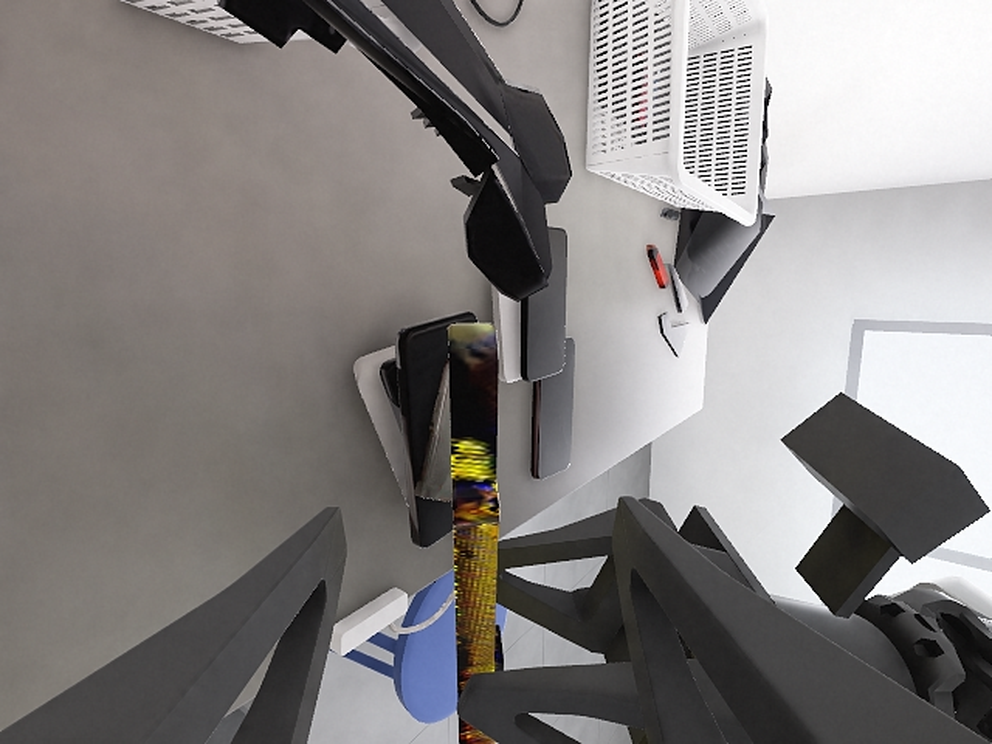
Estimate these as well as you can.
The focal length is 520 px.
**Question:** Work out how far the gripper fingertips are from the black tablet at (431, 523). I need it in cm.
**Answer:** 28.0 cm.

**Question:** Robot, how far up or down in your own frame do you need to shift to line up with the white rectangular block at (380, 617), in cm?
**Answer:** Down 26.1 cm.

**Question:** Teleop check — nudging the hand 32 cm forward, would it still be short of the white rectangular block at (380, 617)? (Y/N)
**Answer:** N.

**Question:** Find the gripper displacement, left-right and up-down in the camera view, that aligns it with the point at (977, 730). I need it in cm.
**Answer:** Right 17.8 cm, down 11.9 cm.

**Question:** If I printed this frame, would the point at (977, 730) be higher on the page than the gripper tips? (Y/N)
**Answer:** N.

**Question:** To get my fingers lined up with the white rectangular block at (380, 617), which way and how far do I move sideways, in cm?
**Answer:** Left 8.0 cm.

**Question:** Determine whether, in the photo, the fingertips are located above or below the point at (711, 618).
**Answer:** Above.

